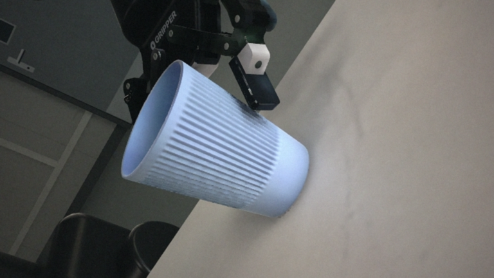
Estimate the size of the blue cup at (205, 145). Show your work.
Actual size ~ 12.4 cm
Edges: (139, 112), (299, 193)
Size in the image = sqrt((299 - 139)**2 + (193 - 112)**2) = 179 px
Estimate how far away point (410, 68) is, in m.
0.33
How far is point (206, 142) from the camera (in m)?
0.35
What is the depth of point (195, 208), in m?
0.54
